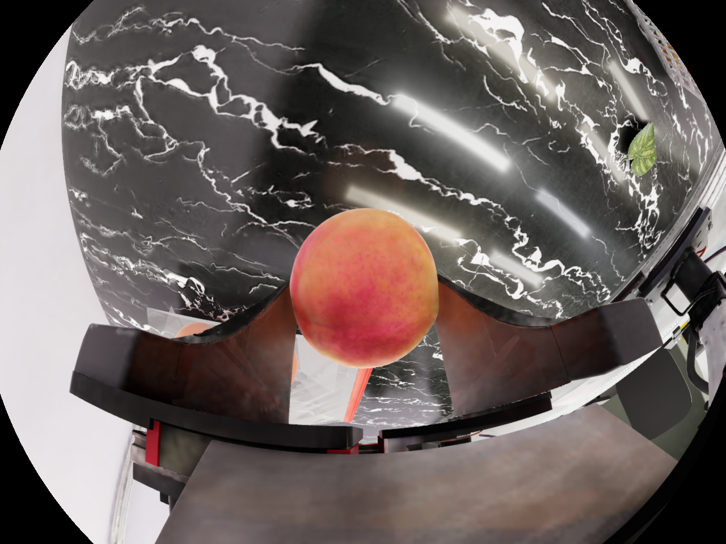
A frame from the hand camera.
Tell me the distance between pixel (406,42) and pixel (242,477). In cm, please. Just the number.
18.9

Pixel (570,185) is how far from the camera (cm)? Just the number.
16.8

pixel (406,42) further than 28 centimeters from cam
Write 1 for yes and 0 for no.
0

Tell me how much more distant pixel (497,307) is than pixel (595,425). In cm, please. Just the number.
6.9

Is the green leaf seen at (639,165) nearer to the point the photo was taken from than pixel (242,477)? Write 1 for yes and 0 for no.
0

